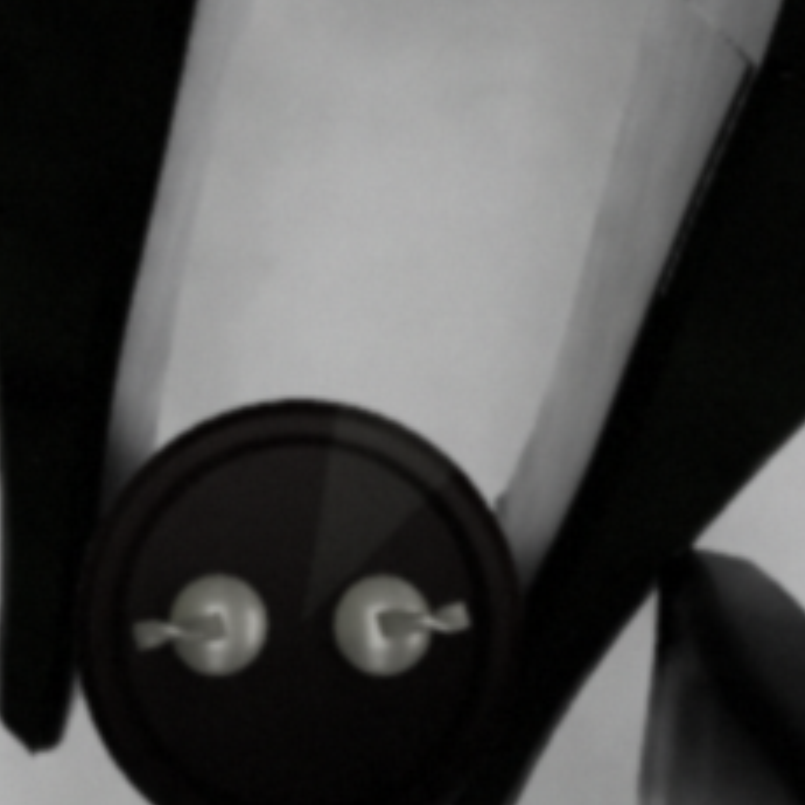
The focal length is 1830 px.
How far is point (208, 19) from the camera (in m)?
0.125
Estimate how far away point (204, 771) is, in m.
0.113
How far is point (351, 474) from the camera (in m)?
0.117
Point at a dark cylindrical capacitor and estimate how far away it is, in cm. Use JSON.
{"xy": [267, 554], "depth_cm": 11.6}
